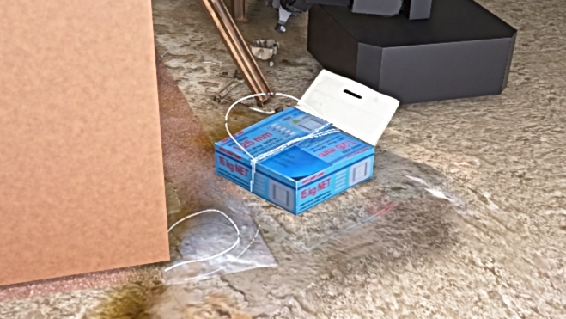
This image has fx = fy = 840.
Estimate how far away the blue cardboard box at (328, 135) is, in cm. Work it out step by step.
True span ~ 52.2 cm
Edge pixels: (247, 190), (387, 95)
Apparent span = sqrt((387 - 247)**2 + (190 - 95)**2) = 169 px
Distance = focal length * true span / apparent span = 840 * 52.2 / 169 = 259.5 cm
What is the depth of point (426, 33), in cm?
286.4
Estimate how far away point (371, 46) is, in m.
2.740
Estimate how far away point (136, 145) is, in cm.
188.7
